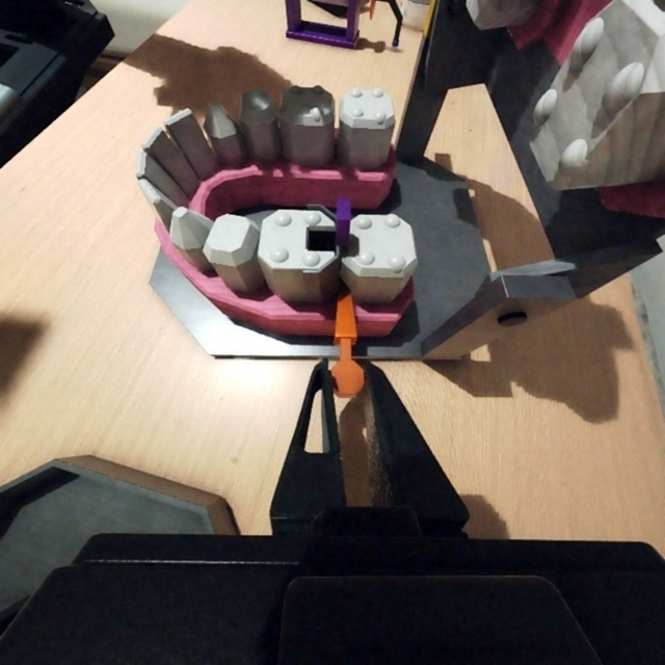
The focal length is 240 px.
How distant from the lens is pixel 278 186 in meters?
0.187

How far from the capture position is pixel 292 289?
0.128 meters

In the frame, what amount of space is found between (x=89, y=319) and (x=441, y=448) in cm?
24.8

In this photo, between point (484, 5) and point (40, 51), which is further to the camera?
point (40, 51)

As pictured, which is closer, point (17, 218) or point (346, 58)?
point (17, 218)

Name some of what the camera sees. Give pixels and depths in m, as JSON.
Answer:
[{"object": "wedge", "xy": [345, 376], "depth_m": 0.112}, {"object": "cradle", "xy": [299, 27], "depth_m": 0.319}]

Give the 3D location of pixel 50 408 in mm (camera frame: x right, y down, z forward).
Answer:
(-170, 46, 145)

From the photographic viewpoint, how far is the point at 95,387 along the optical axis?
151mm

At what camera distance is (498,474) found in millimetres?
142

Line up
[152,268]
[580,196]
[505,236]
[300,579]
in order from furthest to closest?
[505,236], [152,268], [580,196], [300,579]

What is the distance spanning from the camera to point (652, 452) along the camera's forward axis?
0.150 meters

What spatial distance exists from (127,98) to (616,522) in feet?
1.765

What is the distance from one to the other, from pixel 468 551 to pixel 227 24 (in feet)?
1.849

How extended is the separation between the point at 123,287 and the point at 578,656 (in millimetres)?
245

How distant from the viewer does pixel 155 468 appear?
0.447ft

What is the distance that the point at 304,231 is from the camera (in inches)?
4.75

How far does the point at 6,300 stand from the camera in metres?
0.169

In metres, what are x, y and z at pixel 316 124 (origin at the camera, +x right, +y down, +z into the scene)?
(-0.011, -0.136, 0.158)
